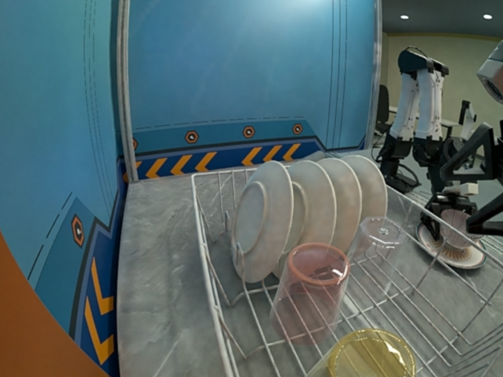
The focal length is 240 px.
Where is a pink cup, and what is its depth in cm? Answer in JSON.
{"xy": [314, 308], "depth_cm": 18.9}
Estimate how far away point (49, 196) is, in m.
0.183
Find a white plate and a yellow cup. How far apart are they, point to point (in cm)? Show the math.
White plate: pixel (264, 202), depth ≈ 29.9 cm
Yellow cup: pixel (363, 370), depth ≈ 11.0 cm
Offset across the image ≈ 11.2 cm
Depth offset = 29.9 − 11.0 = 18.9 cm
Total distance = √(offset across the image² + depth offset²) = √(11.2² + 18.9²) = 22.0 cm
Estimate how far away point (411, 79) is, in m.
0.520
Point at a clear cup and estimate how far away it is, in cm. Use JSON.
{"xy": [371, 246], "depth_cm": 24.1}
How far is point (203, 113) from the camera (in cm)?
72.4
